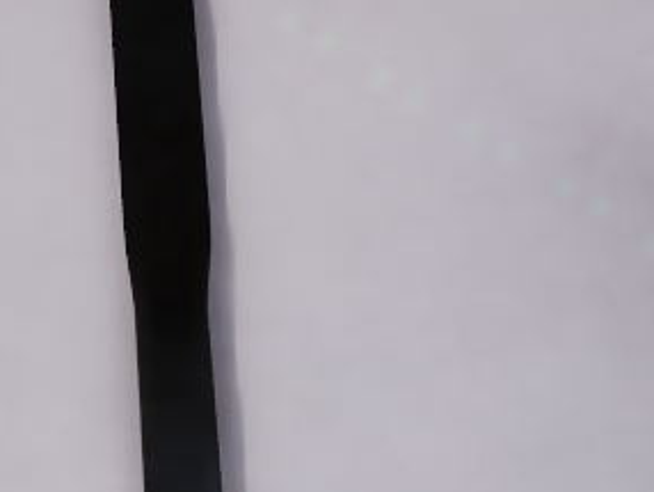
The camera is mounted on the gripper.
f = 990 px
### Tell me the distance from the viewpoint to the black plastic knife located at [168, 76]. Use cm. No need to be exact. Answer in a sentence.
The black plastic knife located at [168, 76] appears at a camera distance of 19 cm.

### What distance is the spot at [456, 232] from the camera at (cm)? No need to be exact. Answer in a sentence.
The distance from the camera to the spot at [456, 232] comes out to 20 cm.

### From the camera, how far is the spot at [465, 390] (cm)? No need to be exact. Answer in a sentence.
Relative to the camera, the spot at [465, 390] sits at a depth of 20 cm.

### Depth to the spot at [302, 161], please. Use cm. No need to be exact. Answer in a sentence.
The picture puts the spot at [302, 161] at a depth of 19 cm.

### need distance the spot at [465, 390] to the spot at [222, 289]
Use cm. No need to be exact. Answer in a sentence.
The spot at [465, 390] and the spot at [222, 289] sit about 5 cm from each other.

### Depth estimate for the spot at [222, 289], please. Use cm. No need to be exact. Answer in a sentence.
Looking through the camera, the spot at [222, 289] is about 20 cm away.

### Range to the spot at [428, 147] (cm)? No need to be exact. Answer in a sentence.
Measured from the camera, the spot at [428, 147] is 19 cm away.

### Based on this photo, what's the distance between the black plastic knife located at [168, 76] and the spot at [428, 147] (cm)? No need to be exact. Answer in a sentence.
The straight-line distance between the black plastic knife located at [168, 76] and the spot at [428, 147] is 5 cm.

